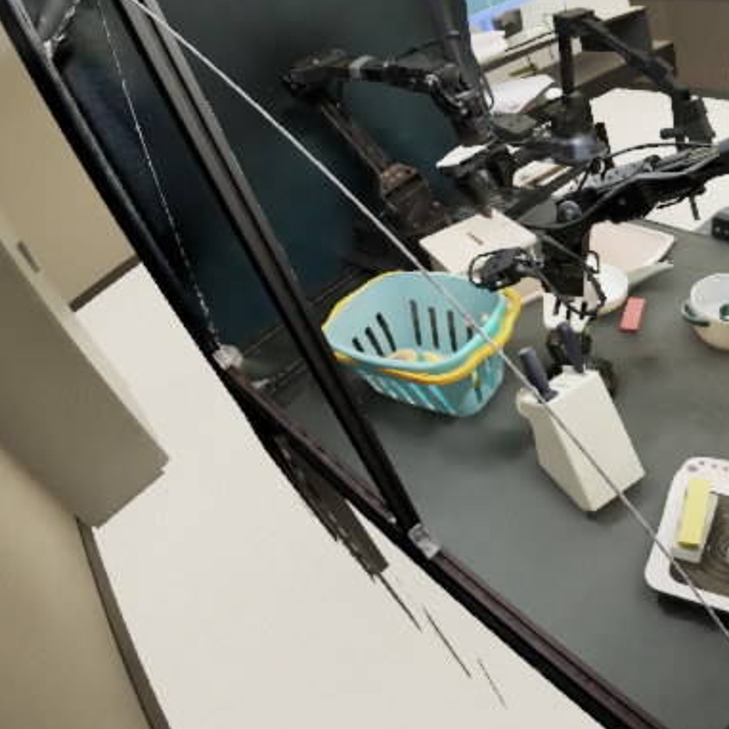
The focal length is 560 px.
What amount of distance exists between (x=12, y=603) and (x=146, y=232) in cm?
94.5

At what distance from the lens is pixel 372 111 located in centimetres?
110.4

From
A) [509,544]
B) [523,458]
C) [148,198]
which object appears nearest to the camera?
[509,544]

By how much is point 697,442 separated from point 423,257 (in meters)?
0.602

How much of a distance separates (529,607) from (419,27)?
111.2 centimetres

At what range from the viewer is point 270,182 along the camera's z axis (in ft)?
3.364

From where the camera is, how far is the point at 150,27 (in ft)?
0.946

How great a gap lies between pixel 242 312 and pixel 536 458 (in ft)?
2.155

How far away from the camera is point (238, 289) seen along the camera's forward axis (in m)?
1.056

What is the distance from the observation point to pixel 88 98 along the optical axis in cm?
77.1

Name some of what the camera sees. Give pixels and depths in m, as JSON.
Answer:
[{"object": "yellow block", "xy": [697, 494], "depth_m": 0.466}, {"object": "teal bin", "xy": [389, 287], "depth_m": 0.856}]

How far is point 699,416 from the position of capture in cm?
60.3

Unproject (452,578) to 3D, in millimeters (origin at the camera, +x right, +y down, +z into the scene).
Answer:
(92, 224, 554)

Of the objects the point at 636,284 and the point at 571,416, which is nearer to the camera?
the point at 571,416

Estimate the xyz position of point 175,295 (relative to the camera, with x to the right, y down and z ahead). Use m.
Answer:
(-0.336, -0.126, 0.957)

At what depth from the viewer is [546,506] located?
59.8 cm

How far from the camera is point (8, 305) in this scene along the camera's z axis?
160.6 centimetres

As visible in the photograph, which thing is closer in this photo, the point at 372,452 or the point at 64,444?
the point at 372,452
